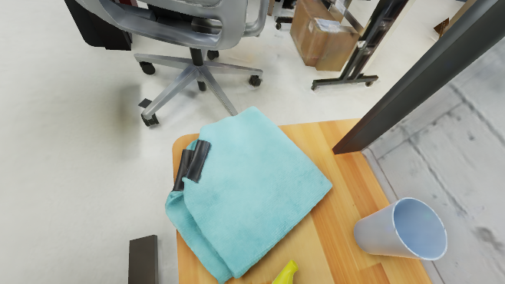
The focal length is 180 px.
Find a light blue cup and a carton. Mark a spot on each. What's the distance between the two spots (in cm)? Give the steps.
Light blue cup: pixel (422, 229), depth ≈ 16.4 cm
Carton: pixel (314, 33), depth ≈ 114.1 cm
Gap across the image ≈ 92.6 cm
Depth gap = 114.1 − 16.4 = 97.7 cm
Total distance = √(gap across the image² + depth gap²) = √(92.6² + 97.7²) = 134.6 cm
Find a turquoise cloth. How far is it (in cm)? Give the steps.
Pixel: (251, 186)
Edges: (183, 238), (288, 138)
Size in pixels = √((288 − 183)² + (238 − 138)²) = 145 px
Real size ≈ 15.6 cm
Depth = focal length × real size ÷ size in pixels = 180 × 15.6 ÷ 145 = 19.4 cm
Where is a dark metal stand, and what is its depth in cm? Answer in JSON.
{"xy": [401, 1], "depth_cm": 85.4}
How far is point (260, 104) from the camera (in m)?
1.05
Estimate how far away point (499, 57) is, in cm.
12.9
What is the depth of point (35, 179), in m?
0.66
